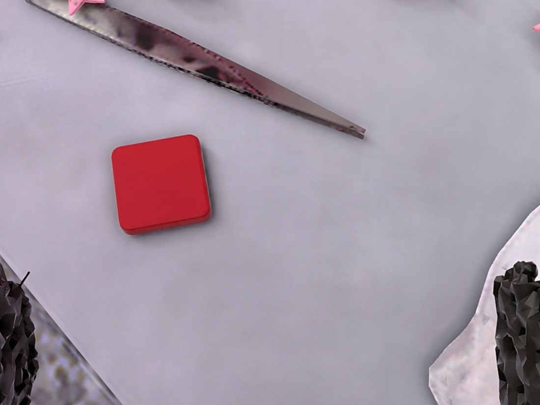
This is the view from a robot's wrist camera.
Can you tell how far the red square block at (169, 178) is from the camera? 20 centimetres
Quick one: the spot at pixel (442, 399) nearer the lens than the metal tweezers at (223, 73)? yes
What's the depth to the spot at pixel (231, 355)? 19 centimetres
